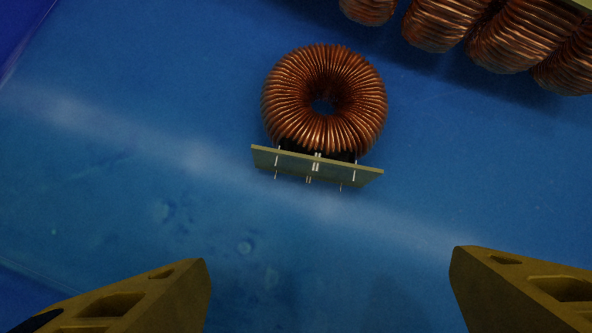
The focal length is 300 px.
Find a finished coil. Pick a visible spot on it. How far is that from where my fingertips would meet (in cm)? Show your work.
Where the fingertips would meet: pixel (325, 265), depth ≈ 9.3 cm
Finished coil: pixel (333, 149), depth ≈ 11.6 cm
Forward = object depth − fingertip depth = 11.6 − 9.3 = 2.3 cm
Right of the fingertips ≈ 0.5 cm
Down from the fingertips ≈ -3.7 cm
Total distance = √(forward² + right² + down²) = √(2.3² + 0.5² + (-3.7)²) = 4.4 cm
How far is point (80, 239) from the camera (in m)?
0.129
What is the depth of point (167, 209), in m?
0.133
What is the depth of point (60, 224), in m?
0.129
